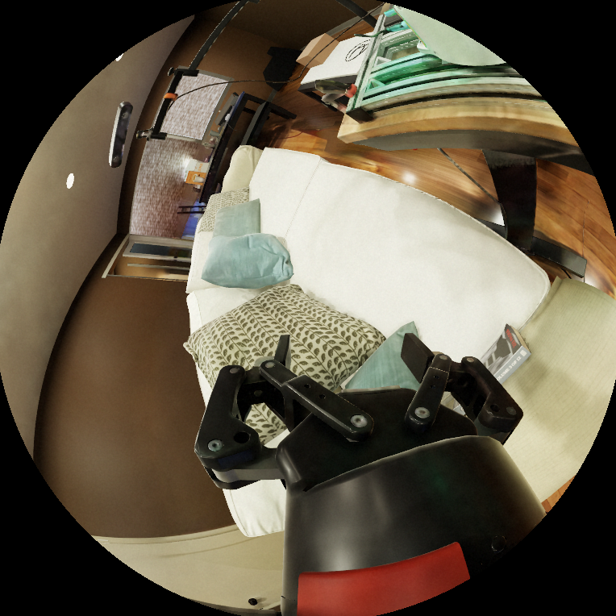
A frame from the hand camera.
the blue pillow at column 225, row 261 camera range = 87.6 cm.
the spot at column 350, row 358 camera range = 49.6 cm.
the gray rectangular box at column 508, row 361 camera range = 23.1 cm.
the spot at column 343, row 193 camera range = 65.2 cm.
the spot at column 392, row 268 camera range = 51.3 cm.
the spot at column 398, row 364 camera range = 38.2 cm.
